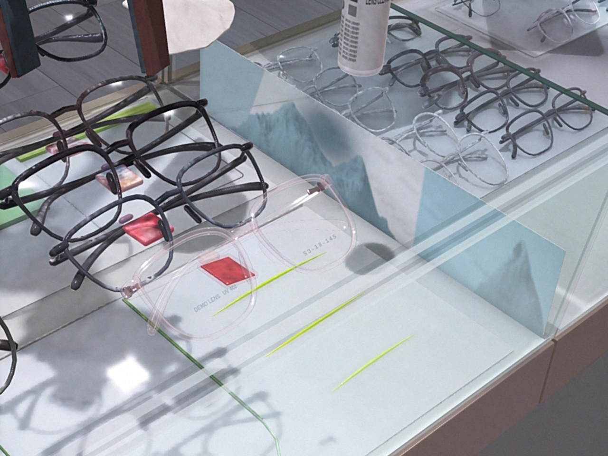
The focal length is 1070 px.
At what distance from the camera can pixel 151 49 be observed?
1.869 ft

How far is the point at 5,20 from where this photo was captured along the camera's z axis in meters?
0.59

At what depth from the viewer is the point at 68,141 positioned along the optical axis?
655 millimetres

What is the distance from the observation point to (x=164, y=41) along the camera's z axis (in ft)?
1.91

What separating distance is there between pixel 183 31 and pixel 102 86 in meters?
0.13

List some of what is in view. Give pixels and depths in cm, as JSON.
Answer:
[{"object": "charcoal eyeglass frames", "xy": [113, 242], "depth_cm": 55.7}, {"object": "white spray bottle", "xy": [362, 40], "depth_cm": 73.3}, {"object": "black eyeglass frames", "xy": [56, 208], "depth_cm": 58.5}, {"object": "clear pink eyeglass frames", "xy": [216, 265], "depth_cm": 54.1}]

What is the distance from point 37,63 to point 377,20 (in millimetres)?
235

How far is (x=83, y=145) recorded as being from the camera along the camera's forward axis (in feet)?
1.98

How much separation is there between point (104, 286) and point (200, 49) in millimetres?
274

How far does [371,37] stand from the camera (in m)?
0.73

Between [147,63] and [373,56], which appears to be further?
[373,56]

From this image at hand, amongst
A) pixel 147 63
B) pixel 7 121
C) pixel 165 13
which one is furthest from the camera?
pixel 165 13

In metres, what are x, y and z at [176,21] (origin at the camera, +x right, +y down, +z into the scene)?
(-0.092, -0.149, 0.770)

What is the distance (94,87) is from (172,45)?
0.12m

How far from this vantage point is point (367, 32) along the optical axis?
28.71 inches

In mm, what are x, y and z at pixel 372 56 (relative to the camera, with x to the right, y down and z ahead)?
(47, -119, 742)

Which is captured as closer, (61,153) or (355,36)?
(61,153)

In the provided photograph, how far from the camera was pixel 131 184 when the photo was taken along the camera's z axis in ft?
2.03
